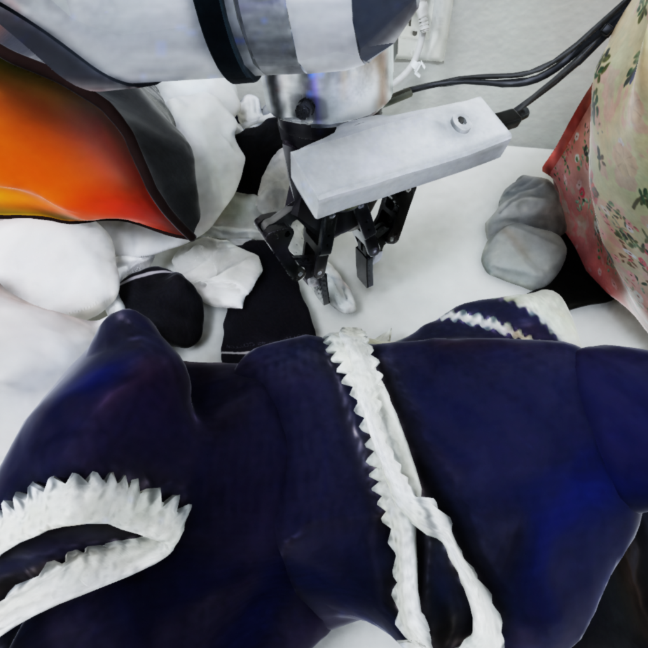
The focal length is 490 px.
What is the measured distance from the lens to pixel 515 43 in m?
0.538

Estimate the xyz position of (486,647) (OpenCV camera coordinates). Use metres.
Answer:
(0.072, 0.143, 0.216)

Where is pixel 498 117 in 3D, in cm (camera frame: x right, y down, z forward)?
(11.2, -13.1, 31.3)

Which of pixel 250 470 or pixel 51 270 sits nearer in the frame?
pixel 250 470

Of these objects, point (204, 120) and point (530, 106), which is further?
point (530, 106)

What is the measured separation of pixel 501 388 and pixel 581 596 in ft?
0.354

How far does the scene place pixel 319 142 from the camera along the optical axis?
0.289 metres

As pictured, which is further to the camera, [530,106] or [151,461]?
[530,106]

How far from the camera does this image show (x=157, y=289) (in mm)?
438

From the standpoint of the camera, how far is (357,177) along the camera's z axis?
0.903ft

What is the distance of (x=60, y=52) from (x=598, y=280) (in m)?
0.458

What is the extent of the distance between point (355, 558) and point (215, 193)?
14.60 inches

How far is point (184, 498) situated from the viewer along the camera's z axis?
0.249m

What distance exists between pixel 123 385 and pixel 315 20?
0.567ft

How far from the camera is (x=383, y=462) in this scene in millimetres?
245

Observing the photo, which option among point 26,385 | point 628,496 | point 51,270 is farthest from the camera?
point 51,270

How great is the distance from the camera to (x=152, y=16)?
0.193m

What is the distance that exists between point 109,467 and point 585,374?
0.238 metres

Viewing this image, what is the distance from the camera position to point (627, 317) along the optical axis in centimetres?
46.0

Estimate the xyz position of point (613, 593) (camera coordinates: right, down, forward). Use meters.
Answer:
(0.170, 0.159, 0.288)

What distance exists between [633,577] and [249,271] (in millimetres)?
382

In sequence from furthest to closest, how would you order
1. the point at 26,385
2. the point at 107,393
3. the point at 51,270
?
1. the point at 51,270
2. the point at 26,385
3. the point at 107,393

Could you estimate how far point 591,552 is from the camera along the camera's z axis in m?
0.251
